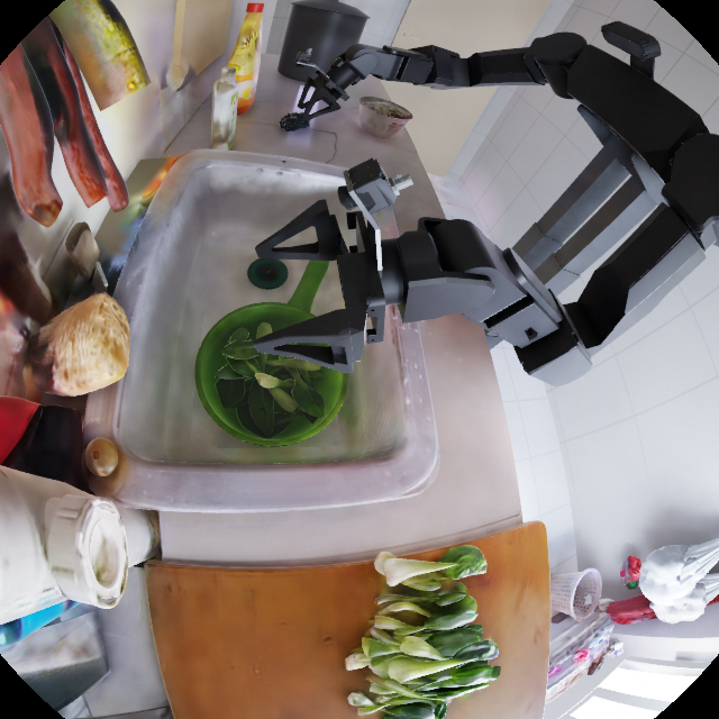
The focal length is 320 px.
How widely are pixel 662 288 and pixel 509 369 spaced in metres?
1.360

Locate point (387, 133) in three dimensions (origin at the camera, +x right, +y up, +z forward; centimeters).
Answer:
(6.7, 54.9, 64.1)

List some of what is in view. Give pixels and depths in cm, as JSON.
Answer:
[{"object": "green drain strainer", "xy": [261, 278], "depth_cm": 50.8}, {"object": "small amber-beige ball", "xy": [99, 456], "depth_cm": 19.4}, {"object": "golden-brown sponge", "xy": [99, 356], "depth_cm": 19.0}]

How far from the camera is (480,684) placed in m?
0.205

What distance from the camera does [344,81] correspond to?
47.4cm

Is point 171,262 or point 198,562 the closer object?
point 198,562

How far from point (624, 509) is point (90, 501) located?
1.755 m

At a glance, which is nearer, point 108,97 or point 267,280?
point 108,97

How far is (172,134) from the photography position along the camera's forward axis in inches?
18.06

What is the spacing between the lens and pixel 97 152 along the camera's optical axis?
115mm

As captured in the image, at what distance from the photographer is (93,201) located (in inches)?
4.84

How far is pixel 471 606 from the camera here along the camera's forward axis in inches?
10.04

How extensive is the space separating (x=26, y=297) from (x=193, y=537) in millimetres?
281

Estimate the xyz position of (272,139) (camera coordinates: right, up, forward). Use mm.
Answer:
(-182, 458, 543)

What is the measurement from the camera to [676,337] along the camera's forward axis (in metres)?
0.850

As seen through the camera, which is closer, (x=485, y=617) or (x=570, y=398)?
(x=485, y=617)

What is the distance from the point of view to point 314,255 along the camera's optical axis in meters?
0.303

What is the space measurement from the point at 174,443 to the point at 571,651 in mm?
1485
